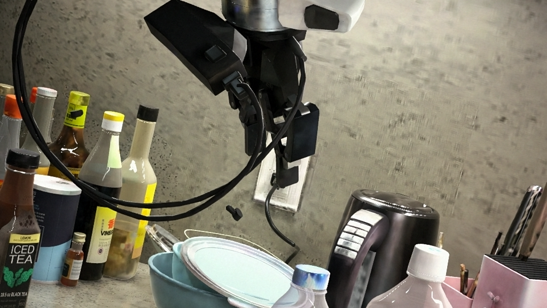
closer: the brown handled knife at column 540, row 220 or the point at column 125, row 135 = the brown handled knife at column 540, row 220
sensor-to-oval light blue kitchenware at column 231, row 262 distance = 1.63m
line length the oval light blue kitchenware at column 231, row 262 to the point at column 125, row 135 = 0.43m
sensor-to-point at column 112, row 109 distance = 1.98m
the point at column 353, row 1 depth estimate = 1.09m
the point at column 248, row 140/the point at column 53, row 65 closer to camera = the point at column 248, row 140
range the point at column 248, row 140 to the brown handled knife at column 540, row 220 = 0.43m
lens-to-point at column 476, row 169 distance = 1.88m
